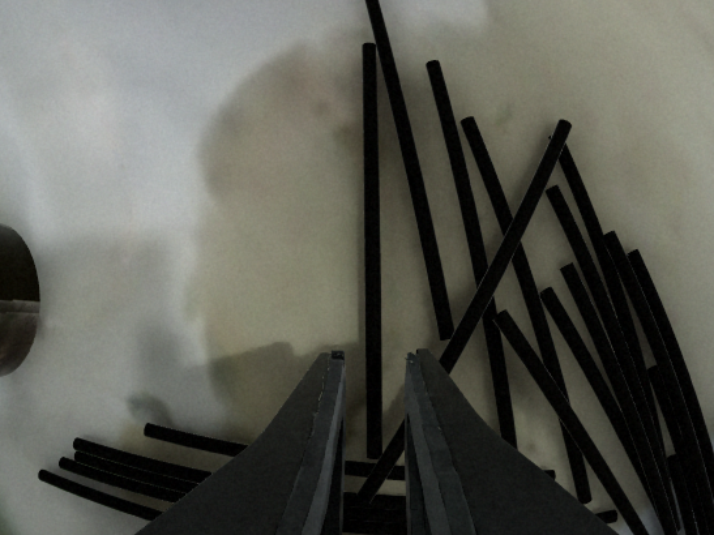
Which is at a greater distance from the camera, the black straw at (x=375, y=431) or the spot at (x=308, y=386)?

the black straw at (x=375, y=431)

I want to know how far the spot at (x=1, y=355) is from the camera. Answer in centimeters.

10.9 centimeters

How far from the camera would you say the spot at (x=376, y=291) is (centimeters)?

11.6 centimeters

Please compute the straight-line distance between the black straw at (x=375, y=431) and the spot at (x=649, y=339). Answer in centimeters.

7.9 centimeters

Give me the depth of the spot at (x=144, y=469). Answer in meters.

0.115 meters

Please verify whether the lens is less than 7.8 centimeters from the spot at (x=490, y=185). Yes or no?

no

